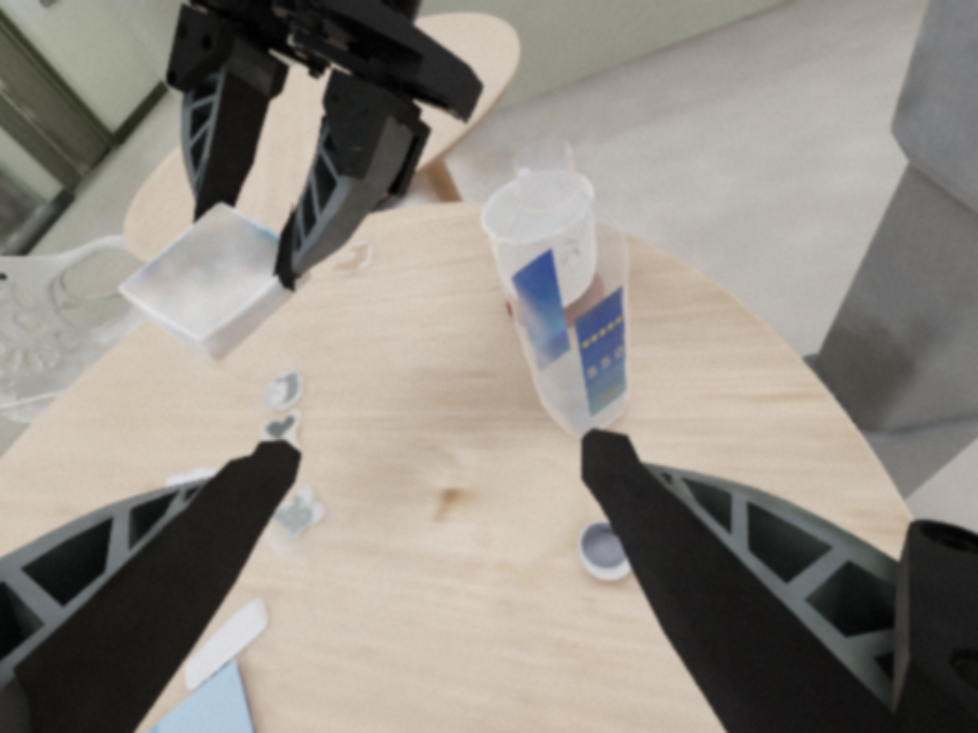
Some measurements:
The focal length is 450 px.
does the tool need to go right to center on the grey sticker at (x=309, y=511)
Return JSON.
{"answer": false}
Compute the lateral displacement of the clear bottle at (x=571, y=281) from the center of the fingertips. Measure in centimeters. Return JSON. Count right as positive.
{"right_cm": 6.9}
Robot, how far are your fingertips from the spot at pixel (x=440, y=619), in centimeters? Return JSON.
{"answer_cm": 24.1}
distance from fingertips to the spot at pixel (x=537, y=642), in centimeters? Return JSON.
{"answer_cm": 22.9}
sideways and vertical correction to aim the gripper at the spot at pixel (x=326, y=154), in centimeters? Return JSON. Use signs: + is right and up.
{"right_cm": -4.1, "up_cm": 8.8}
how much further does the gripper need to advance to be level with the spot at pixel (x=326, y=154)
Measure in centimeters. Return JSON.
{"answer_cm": 8.1}
